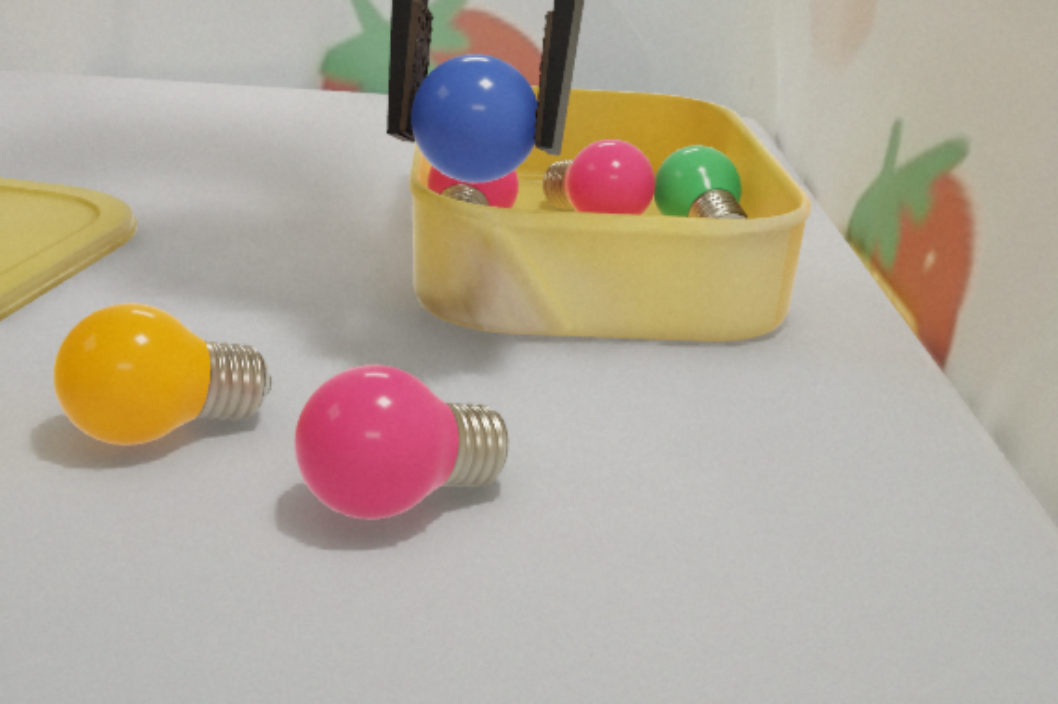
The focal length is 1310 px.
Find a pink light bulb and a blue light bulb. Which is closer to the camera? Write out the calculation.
Pink light bulb: at (395, 459), depth ≈ 35.5 cm
Blue light bulb: at (475, 104), depth ≈ 42.6 cm
Depths: 35.5 < 42.6
Closer: pink light bulb
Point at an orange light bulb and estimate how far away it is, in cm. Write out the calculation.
Position in the image: (164, 383)
Endpoints: (56, 390), (252, 345)
Apparent size = √((252 − 56)² + (390 − 345)²) = 201 px
Real size ≈ 6.2 cm
Distance = focal length × real size ÷ apparent size = 1310 × 6.2 ÷ 201 = 40.4 cm
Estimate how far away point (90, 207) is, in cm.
60.9
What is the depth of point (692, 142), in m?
0.72
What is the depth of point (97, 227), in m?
0.58
